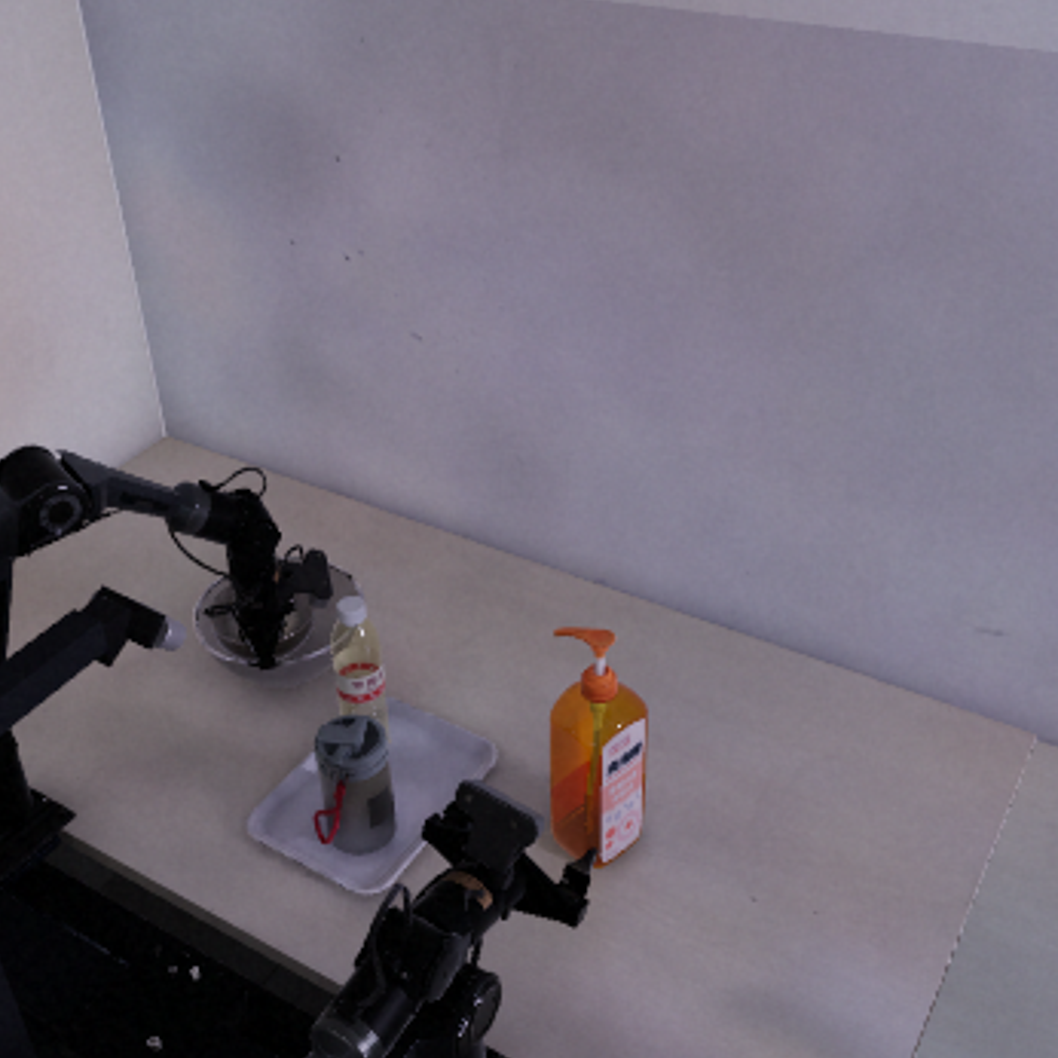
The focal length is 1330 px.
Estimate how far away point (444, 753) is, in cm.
157.0
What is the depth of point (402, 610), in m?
1.80
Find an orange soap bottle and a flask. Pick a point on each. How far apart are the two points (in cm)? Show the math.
Orange soap bottle: at (603, 753), depth ≈ 132.6 cm
Flask: at (368, 784), depth ≈ 139.1 cm
Offset in the image plane ≈ 24.5 cm
Depth offset = 139.1 − 132.6 = 6.5 cm
Total distance = √(offset in the image plane² + depth offset²) = √(24.5² + 6.5²) = 25.3 cm
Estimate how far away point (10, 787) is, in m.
1.42
